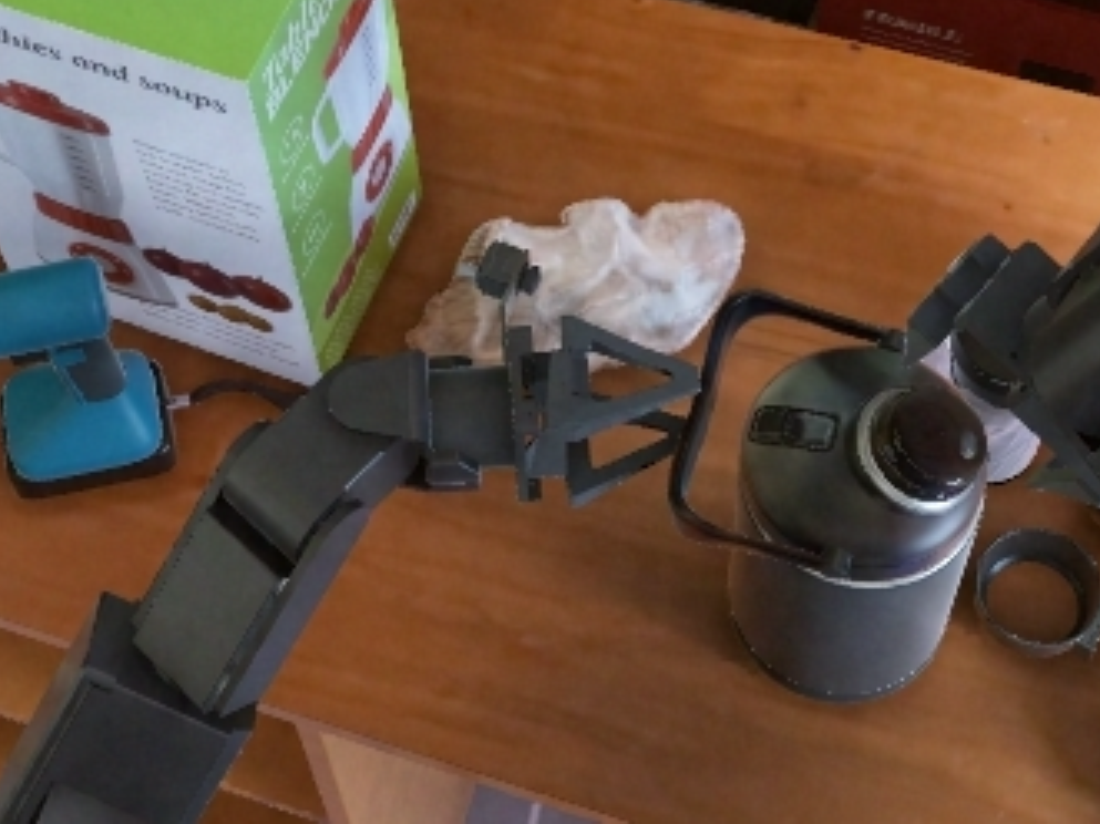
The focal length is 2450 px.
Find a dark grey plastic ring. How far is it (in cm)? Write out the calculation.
Location: (1065, 559)
Edges: (1042, 657), (1050, 531)
Apparent span = √((1050 − 1042)² + (657 − 531)²) = 126 px
Real span ≈ 7.9 cm
Distance from the camera = focal length × real span ÷ apparent span = 2450 × 7.9 ÷ 126 = 153.6 cm
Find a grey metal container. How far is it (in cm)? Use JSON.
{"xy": [825, 649], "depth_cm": 141.0}
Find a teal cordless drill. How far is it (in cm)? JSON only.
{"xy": [108, 426], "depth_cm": 156.7}
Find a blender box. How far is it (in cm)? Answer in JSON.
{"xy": [240, 134], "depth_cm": 136.4}
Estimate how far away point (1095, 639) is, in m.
1.465
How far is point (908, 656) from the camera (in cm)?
143.3
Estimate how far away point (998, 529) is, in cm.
153.4
